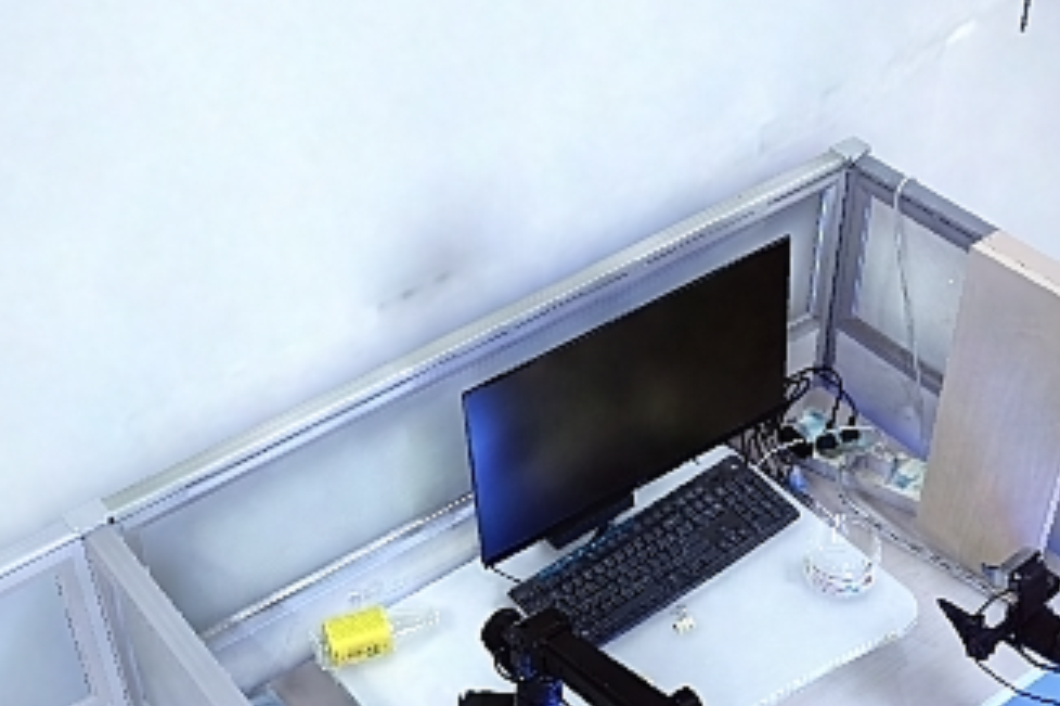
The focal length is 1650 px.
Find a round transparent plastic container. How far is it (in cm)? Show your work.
Location: (843, 570)
Endpoints: (842, 514), (842, 598)
Size in the image = 598 - 514 = 84 px
Actual size: about 12.5 cm
Depth = focal length * actual size / size in the image = 1650 * 12.5 / 84 = 245.5 cm
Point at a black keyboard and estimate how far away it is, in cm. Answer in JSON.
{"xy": [736, 499], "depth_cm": 244.1}
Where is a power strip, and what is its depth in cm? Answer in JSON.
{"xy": [899, 479], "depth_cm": 252.6}
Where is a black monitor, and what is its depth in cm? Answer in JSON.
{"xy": [570, 395], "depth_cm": 221.6}
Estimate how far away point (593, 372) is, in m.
2.22
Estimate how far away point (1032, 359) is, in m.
2.15
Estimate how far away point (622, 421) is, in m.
2.30
